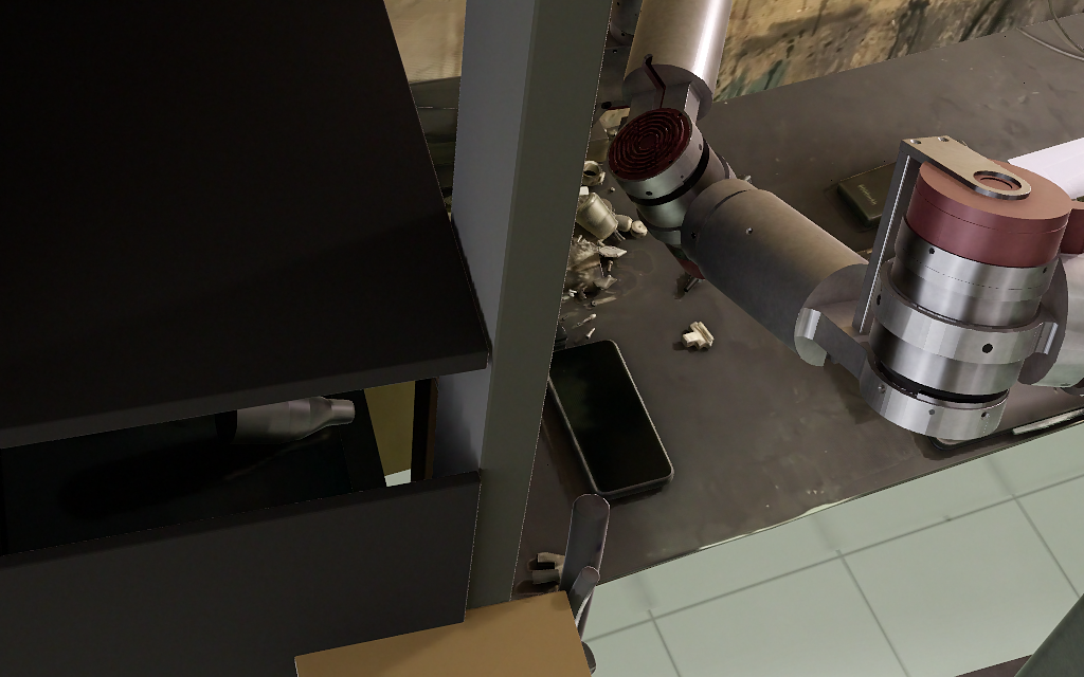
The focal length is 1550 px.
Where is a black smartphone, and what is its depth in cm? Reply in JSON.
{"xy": [613, 453], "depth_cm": 143.3}
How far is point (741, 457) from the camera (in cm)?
146.6
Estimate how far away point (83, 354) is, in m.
0.94
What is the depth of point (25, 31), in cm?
109.5
